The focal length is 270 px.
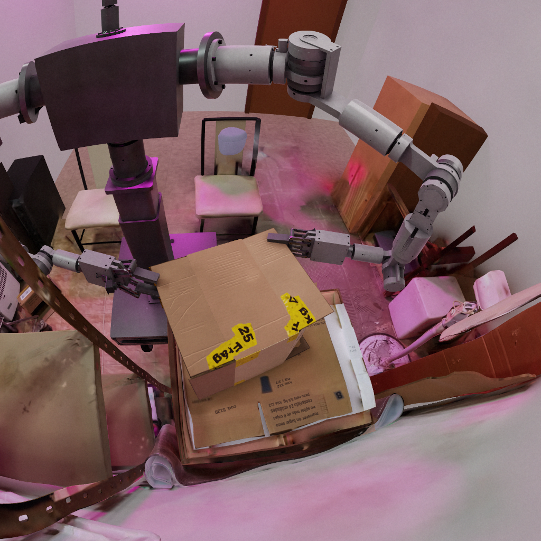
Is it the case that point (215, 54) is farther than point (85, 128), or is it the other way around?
point (85, 128)

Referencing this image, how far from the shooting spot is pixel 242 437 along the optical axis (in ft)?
2.009

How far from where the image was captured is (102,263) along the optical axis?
0.556m

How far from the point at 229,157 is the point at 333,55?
56.35 inches

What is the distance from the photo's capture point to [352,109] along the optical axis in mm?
470

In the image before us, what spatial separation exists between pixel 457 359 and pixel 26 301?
2.328m

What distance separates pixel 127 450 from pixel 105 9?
45.49 inches

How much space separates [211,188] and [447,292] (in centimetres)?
180.0

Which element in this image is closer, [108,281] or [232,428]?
[108,281]

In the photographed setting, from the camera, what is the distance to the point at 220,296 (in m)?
0.620

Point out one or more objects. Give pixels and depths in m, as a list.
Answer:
- brown cardboard box (221,336): 0.561 m
- brown metal shelf rack (66,414): 0.337 m
- chair (212,194): 1.679 m

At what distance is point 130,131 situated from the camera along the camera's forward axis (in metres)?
0.520

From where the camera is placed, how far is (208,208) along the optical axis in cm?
161.3

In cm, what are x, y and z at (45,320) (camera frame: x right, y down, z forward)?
(-159.4, 35.7, 143.9)

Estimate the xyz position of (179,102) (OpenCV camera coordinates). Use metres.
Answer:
(-0.221, -0.409, 0.550)

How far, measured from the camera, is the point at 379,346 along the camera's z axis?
176.3 centimetres

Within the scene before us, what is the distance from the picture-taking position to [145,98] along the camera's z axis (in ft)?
1.510

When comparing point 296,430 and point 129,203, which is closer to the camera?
point 296,430
